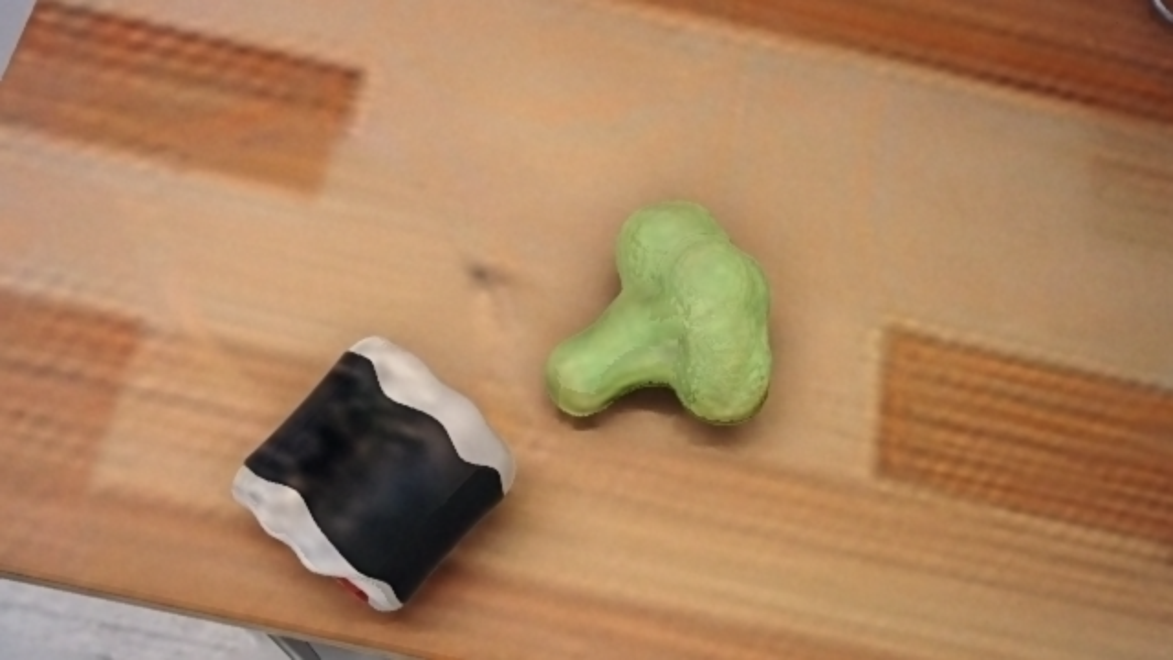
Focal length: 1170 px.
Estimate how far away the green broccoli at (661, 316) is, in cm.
20.2
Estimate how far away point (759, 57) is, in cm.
24.1
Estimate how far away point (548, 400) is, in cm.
20.8
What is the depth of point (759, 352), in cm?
19.2
